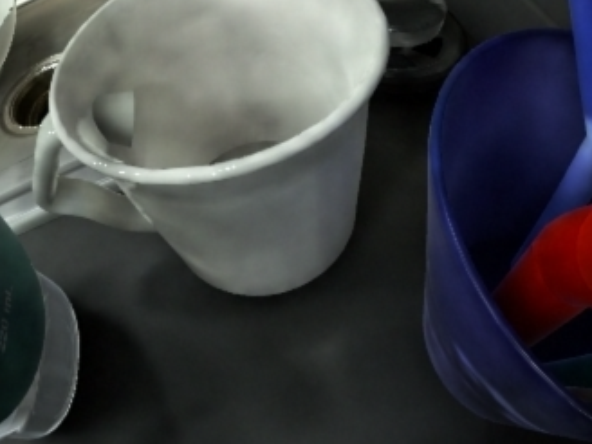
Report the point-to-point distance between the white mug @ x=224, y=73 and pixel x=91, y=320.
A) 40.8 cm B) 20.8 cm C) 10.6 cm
C
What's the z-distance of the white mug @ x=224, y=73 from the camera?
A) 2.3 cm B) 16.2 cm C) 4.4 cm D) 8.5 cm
B
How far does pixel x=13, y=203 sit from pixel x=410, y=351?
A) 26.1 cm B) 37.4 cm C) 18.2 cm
C
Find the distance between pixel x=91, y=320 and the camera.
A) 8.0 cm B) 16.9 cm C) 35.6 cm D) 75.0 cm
B
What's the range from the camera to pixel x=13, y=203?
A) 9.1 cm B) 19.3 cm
B
